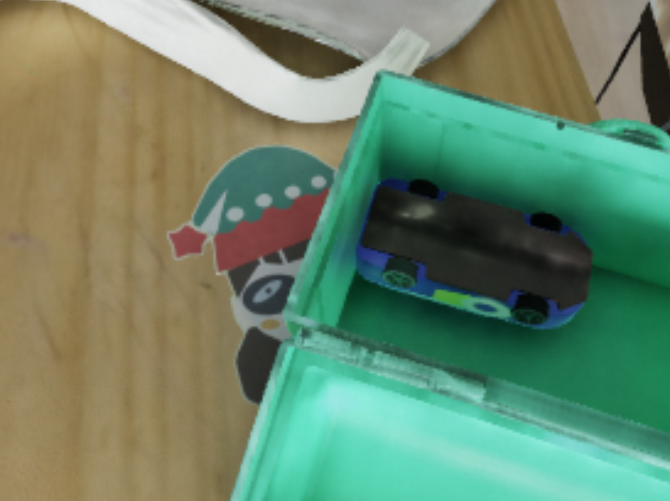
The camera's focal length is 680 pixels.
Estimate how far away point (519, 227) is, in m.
0.203
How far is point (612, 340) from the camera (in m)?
0.211
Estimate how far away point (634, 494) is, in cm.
16.8
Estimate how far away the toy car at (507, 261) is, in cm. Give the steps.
Actual size: about 6.7 cm
Edge pixels: (363, 222), (588, 284)
Size in pixels = sqrt((588 - 363)^2 + (284 - 222)^2) = 233 px
Depth = focal length * actual size / size in pixels = 680 * 6.7 / 233 = 19.6 cm
